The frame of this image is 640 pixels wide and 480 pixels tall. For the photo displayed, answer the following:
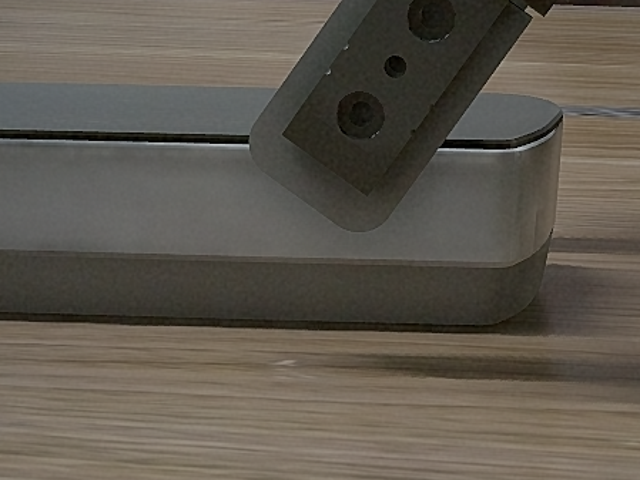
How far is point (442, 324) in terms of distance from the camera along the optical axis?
16.95 inches

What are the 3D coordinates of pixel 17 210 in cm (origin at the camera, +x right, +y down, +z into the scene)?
(-4.4, -0.4, 43.2)

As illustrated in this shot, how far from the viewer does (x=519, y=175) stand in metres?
0.424

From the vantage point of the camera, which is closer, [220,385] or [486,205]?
[220,385]

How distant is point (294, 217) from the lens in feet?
1.401

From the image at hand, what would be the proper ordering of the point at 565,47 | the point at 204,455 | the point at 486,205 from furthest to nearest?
the point at 565,47, the point at 486,205, the point at 204,455

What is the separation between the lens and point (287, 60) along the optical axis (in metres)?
0.781

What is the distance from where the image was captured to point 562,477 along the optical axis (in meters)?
0.346

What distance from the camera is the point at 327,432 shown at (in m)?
0.369

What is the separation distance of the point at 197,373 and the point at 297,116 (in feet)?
0.124

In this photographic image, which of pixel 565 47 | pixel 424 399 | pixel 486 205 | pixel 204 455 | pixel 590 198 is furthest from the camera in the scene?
pixel 565 47

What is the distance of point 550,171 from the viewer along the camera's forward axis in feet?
1.443

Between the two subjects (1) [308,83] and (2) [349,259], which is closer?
(1) [308,83]

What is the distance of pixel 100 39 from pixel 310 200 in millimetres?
438

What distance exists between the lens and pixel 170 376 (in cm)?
40.0

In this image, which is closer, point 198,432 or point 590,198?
point 198,432

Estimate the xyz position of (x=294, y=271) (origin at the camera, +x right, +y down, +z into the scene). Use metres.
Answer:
(-0.004, 0.005, 0.430)

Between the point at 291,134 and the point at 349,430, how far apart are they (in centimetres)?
4.6

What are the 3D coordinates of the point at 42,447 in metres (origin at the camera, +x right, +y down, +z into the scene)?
(-0.033, 0.025, 0.360)

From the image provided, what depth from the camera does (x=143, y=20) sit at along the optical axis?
2.906 feet

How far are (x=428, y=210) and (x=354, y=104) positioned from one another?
0.031m

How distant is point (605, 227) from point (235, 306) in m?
0.108

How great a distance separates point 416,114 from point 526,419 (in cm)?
4.4
